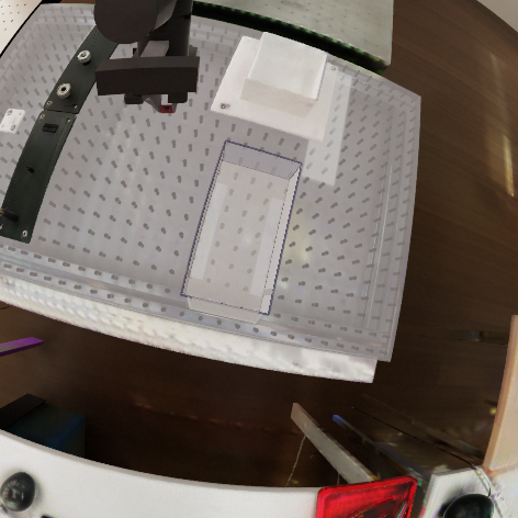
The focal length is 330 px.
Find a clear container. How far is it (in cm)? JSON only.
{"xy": [229, 258], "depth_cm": 41.5}
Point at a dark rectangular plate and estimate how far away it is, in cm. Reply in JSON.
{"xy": [56, 134], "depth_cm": 34.7}
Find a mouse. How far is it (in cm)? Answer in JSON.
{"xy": [20, 483], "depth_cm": 31.0}
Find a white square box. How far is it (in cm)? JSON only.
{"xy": [286, 68], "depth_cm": 45.8}
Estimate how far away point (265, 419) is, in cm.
116.3
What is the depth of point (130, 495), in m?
0.393
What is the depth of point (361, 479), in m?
0.639
